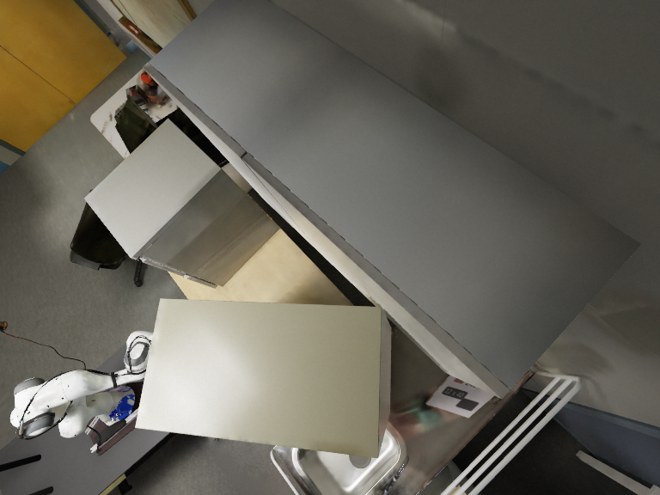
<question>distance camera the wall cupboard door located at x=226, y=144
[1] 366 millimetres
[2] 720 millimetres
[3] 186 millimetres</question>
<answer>[2] 720 millimetres</answer>
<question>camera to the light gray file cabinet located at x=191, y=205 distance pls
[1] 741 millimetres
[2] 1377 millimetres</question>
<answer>[2] 1377 millimetres</answer>
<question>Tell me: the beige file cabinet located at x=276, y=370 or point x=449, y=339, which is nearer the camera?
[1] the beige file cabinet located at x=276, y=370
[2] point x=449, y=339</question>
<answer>[2] point x=449, y=339</answer>
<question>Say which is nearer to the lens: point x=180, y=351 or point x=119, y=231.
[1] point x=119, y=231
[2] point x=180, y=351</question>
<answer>[2] point x=180, y=351</answer>
